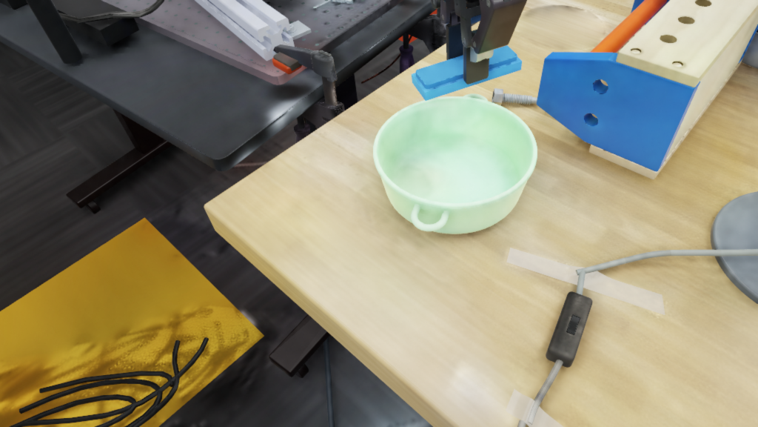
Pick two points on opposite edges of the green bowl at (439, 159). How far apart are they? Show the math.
Real span ≈ 15.3 cm
Edges: (385, 187), (534, 137)
Span in pixels = √((534 - 385)² + (187 - 137)²) = 157 px
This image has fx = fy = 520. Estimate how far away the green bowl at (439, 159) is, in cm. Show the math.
Depth = focal length · real span / span in pixels = 520 · 15.3 / 157 = 50.7 cm
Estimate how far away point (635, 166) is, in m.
0.53
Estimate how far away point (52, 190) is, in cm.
172.1
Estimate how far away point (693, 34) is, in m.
0.48
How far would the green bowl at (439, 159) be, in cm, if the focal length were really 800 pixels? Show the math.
Depth = focal length · real span / span in pixels = 800 · 15.3 / 157 = 78.0 cm
